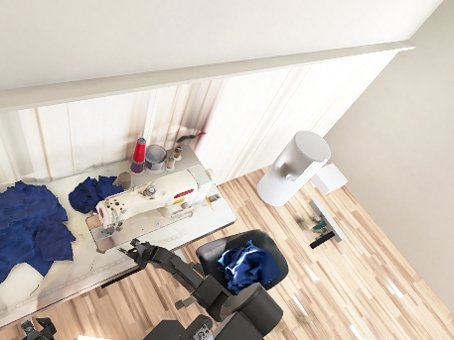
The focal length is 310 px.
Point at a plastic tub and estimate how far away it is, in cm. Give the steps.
Position in the image: (157, 155)
Edges: (154, 170), (156, 144)
Size in the image = sqrt((156 - 154)**2 + (170 - 144)**2) = 26 px
Actual size ~ 13.5 cm
Depth = focal length * actual size / size in the image = 310 * 13.5 / 26 = 161.0 cm
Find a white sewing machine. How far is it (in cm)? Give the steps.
Position in the image: (128, 223)
Edges: (89, 229), (210, 179)
Size in the image = sqrt((210 - 89)**2 + (229 - 179)**2) = 131 px
Actual size ~ 59.3 cm
Depth = focal length * actual size / size in the image = 310 * 59.3 / 131 = 140.3 cm
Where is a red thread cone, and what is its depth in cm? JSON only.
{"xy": [139, 149], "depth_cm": 147.0}
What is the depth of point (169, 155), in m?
1.741
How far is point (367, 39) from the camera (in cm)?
201.5
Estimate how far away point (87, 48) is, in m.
1.045
